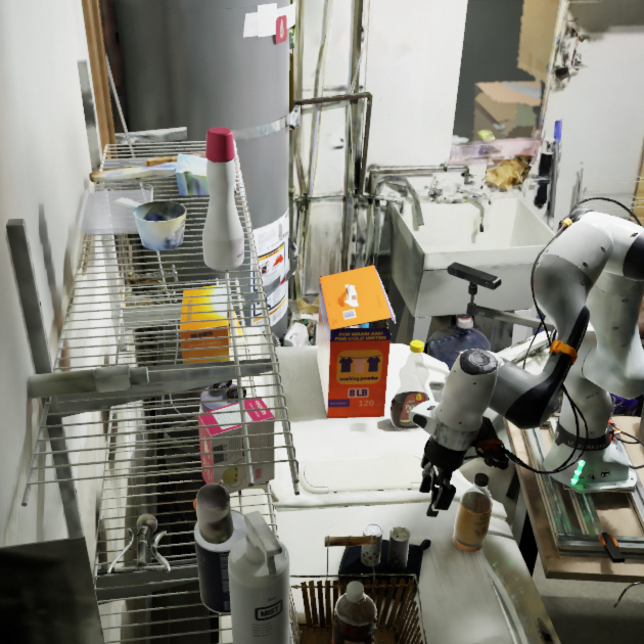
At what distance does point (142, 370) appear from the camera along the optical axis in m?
1.002

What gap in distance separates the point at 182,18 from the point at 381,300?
86.7cm

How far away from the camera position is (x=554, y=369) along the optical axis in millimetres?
1440

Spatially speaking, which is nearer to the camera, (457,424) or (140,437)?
(457,424)

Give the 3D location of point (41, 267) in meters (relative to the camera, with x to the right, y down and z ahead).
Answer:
(-0.402, -0.078, 1.118)

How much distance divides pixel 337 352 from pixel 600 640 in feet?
4.742

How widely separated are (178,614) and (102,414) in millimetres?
1197

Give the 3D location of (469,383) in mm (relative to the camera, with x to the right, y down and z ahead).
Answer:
(259, 109, 1388)

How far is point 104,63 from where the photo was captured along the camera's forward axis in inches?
74.37

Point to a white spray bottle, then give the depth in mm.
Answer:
(267, 560), 954 mm

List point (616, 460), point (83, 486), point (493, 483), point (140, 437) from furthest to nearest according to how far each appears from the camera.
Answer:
point (493, 483)
point (140, 437)
point (616, 460)
point (83, 486)

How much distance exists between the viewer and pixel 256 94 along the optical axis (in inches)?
84.40

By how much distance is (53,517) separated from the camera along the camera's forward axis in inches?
42.36

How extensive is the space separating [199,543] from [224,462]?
0.247 m

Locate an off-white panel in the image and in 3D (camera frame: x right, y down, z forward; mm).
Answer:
(371,470), at (120, 359, 1893)

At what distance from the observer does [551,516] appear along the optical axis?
187.7 cm

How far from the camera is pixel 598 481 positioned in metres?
1.939

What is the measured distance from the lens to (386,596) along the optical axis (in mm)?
1517

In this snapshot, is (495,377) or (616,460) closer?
(495,377)
